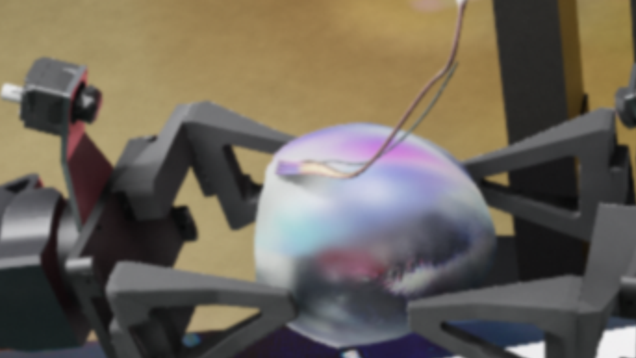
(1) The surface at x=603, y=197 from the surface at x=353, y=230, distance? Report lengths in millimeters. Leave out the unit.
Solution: 136
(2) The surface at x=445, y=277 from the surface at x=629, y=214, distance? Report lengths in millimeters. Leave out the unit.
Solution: 81
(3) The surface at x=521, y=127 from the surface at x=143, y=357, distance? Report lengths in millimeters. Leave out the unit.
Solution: 616
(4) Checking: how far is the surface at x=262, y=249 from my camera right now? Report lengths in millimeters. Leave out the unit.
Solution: 850
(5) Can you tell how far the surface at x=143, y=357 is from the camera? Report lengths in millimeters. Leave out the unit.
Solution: 857
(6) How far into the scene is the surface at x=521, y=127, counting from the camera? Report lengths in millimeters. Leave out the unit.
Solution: 1419
